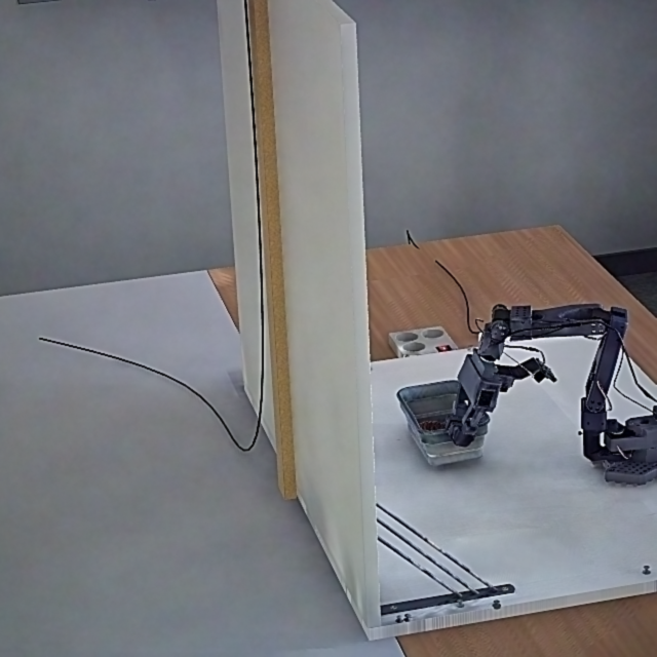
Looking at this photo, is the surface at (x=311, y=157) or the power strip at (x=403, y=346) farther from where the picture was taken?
power strip at (x=403, y=346)

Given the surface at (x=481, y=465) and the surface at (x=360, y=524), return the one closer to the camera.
surface at (x=360, y=524)

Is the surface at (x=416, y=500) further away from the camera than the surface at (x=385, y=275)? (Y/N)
N

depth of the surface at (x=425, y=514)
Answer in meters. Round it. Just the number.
2.8

